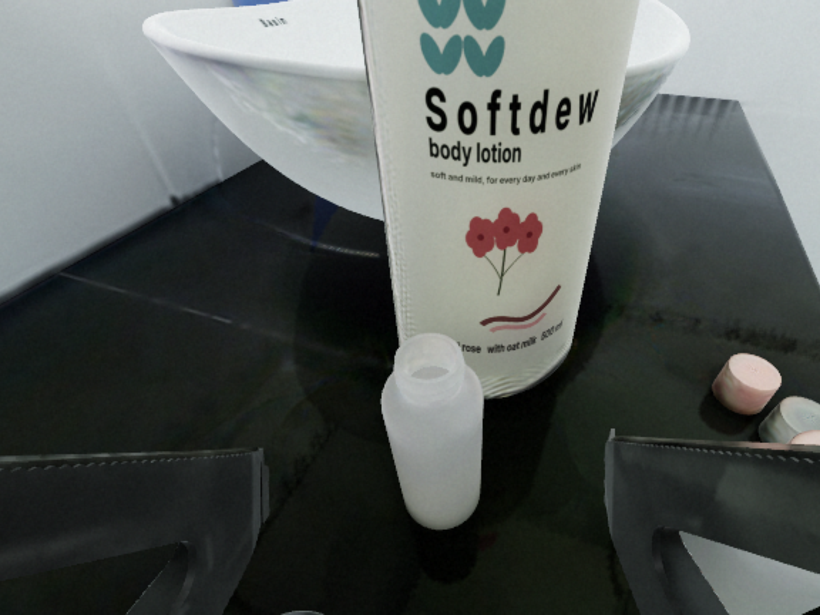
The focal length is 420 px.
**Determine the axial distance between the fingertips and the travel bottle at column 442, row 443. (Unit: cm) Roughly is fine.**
roughly 5 cm

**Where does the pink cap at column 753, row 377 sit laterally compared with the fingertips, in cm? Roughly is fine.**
right: 14 cm

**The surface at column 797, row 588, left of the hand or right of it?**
right

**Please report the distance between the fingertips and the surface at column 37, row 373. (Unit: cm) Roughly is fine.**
roughly 28 cm

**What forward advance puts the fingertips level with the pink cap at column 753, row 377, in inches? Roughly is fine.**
roughly 5 in

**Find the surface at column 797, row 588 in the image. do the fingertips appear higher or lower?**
higher

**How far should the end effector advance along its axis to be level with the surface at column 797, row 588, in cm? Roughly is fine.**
roughly 2 cm

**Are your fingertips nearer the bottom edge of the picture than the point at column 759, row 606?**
no

